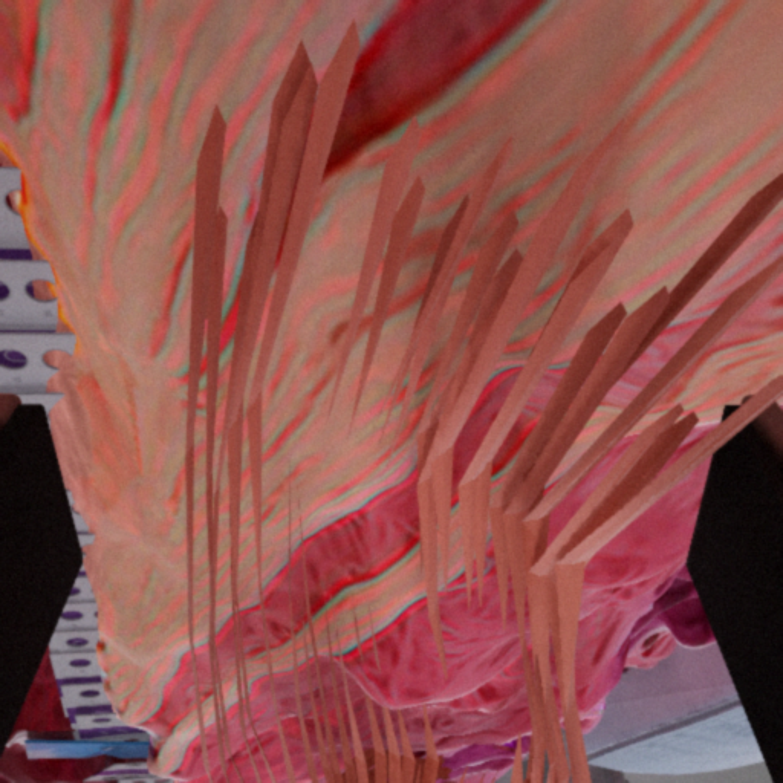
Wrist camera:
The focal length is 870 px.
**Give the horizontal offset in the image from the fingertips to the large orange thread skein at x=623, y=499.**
right by 3.8cm

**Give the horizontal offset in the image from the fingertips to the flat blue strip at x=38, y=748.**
left by 18.9cm

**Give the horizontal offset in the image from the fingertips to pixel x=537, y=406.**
right by 4.0cm

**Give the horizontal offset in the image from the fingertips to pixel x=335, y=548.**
left by 1.6cm

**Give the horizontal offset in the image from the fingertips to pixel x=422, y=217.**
right by 0.8cm

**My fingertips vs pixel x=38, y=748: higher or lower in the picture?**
higher

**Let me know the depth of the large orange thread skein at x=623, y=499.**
13.8cm

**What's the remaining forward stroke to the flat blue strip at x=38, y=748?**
19.7cm

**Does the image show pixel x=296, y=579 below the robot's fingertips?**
yes

